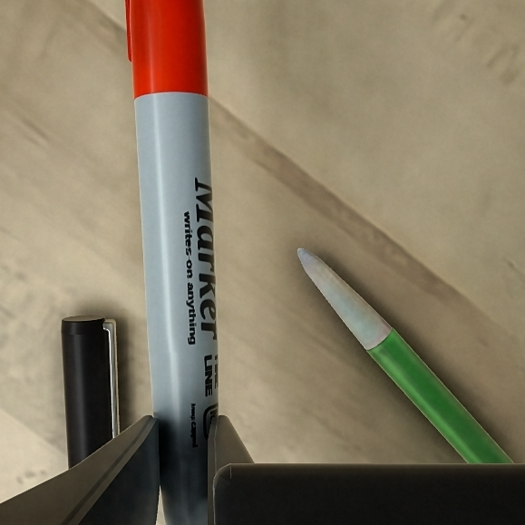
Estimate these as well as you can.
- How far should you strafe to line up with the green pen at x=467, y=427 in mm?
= right: 65
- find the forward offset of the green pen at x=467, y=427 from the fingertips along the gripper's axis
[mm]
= 21
